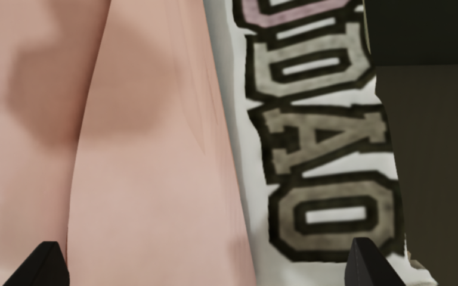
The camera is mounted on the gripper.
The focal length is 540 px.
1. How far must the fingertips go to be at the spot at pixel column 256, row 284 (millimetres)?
53 millimetres.
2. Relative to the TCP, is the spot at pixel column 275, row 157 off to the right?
Yes.
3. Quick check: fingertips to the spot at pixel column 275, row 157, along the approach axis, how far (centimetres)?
4.9 centimetres.
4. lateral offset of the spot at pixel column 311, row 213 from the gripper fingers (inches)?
Right by 1.1 inches.
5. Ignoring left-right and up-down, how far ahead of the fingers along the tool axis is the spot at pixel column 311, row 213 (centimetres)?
3.5 centimetres.
